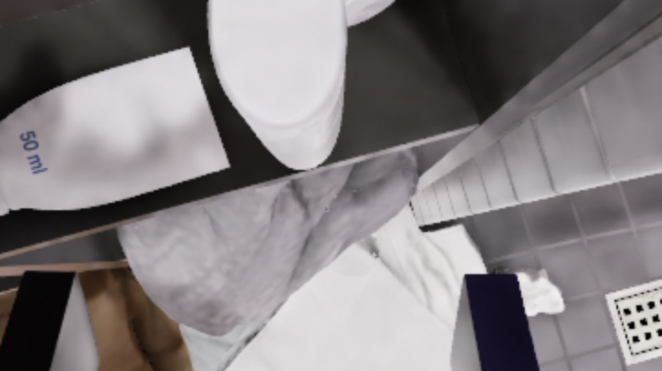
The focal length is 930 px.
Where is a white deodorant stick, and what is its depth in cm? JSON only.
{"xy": [262, 30], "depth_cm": 20.2}
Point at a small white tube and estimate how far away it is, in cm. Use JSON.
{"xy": [134, 141], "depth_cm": 30.7}
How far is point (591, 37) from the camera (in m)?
0.19
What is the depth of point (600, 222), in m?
0.94
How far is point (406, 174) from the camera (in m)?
0.54
